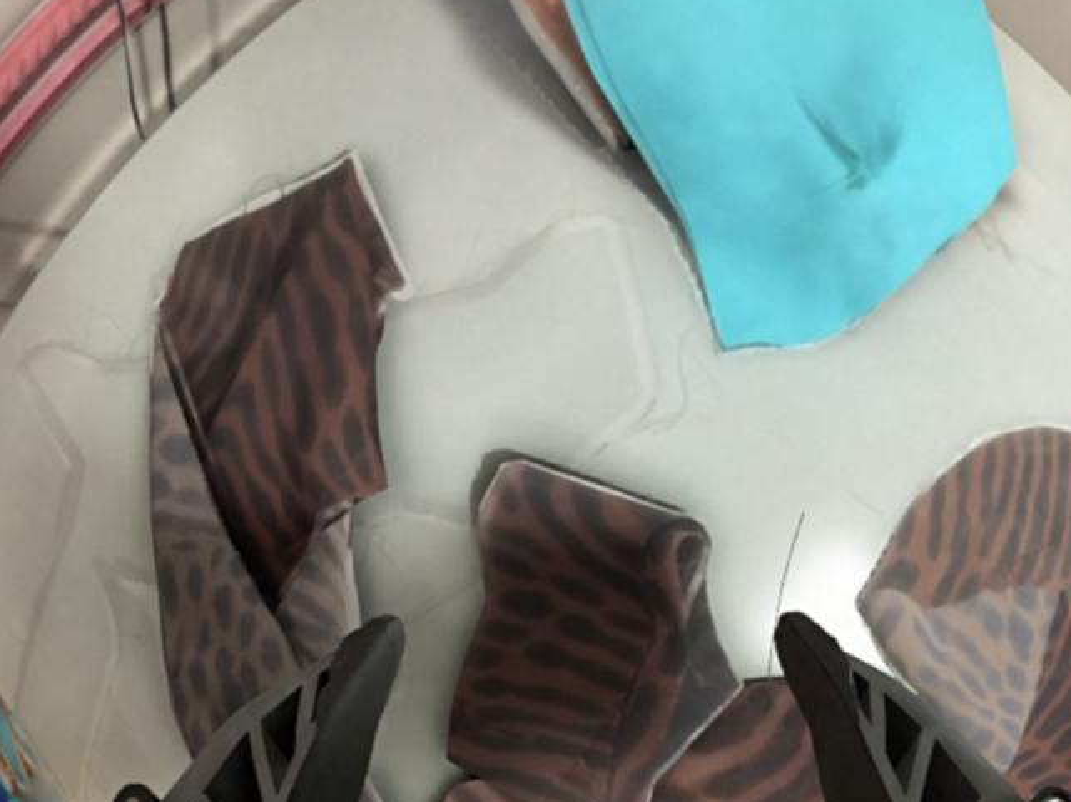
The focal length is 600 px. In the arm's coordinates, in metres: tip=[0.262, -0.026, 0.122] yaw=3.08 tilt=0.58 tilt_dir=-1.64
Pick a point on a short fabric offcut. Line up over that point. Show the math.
Short fabric offcut: pixel (560, 684)
Going straight down, the gripper lands at: (594, 609)
Gap right in the image ≈ -0.010 m
Gap up in the image ≈ -0.023 m
Image right, in the arm's axes = (cos(yaw), sin(yaw)) = (cos(3.08), sin(3.08)) = (-0.998, 0.062)
Image up, in the arm's axes = (-sin(yaw), cos(yaw)) = (-0.062, -0.998)
Move = gap right · image right + gap up · image up = -0.010 · (-0.998, 0.062) + (-0.023) · (-0.062, -0.998) = (0.011, 0.022) m
Target = tip + move = (0.262, -0.026) + (0.011, 0.022) = (0.273, -0.004) m
Distance to move = √(0.011² + 0.022²) = 0.025 m
Lined up before moving (within 0.02 m)? 0.025 ≥ 0.02, so no
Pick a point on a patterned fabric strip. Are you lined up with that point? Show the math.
Patterned fabric strip: pixel (286, 441)
Going straight down, the gripper lands at: (594, 609)
Gap right in the image ≈ -0.091 m
Gap up in the image ≈ 0.043 m
Image right, in the arm's axes = (cos(yaw), sin(yaw)) = (cos(3.08), sin(3.08)) = (-0.998, 0.062)
Image up, in the arm's axes = (-sin(yaw), cos(yaw)) = (-0.062, -0.998)
Move = gap right · image right + gap up · image up = -0.091 · (-0.998, 0.062) + 0.043 · (-0.062, -0.998) = (0.088, -0.049) m
Target = tip + move = (0.262, -0.026) + (0.088, -0.049) = (0.350, -0.075) m
Distance to move = √(0.088² + (-0.049)²) = 0.101 m
Lined up (within 0.02 m)? 0.101 ≥ 0.02, so no
